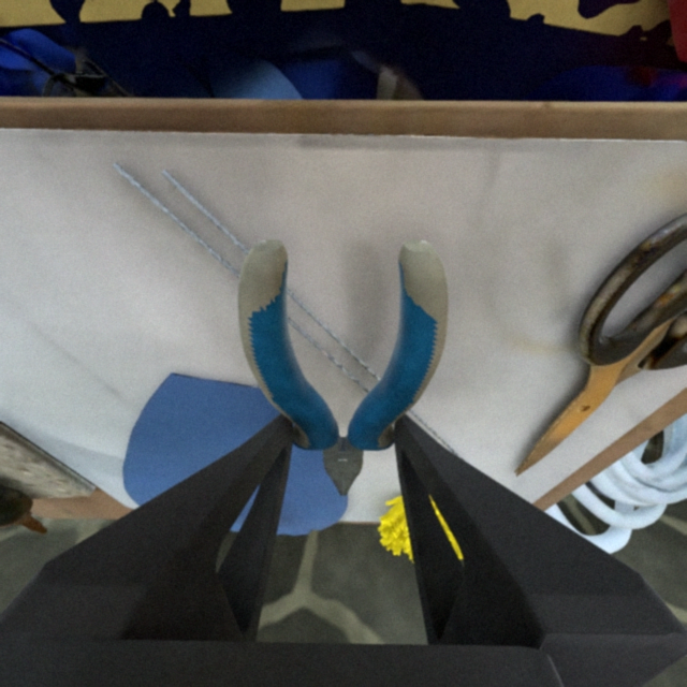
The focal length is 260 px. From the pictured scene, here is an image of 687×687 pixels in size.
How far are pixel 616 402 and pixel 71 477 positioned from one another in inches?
15.34

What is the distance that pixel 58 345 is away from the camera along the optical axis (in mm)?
127

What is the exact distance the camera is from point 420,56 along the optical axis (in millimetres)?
271

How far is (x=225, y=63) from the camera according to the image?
0.829ft

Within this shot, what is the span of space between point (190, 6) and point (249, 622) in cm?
45.6

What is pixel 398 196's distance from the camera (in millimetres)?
84

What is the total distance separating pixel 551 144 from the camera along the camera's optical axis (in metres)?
0.075

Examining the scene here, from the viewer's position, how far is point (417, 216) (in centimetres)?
8.8

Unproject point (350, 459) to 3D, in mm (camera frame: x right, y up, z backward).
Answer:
(3, -56, -124)

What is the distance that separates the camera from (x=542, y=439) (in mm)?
162

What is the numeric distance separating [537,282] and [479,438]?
0.115 m

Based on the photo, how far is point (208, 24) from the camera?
260mm

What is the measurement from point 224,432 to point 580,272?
0.201 meters

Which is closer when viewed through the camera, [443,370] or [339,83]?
[443,370]

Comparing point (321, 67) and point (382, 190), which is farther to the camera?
point (321, 67)

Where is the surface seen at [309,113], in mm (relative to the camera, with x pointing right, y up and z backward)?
(-10, 65, -74)

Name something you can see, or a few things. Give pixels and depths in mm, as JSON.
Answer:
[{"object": "soldering iron", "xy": [20, 509], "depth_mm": 216}, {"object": "thin grey wire", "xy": [172, 180], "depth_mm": 80}, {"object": "speckled tile", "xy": [38, 473], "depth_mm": 200}]
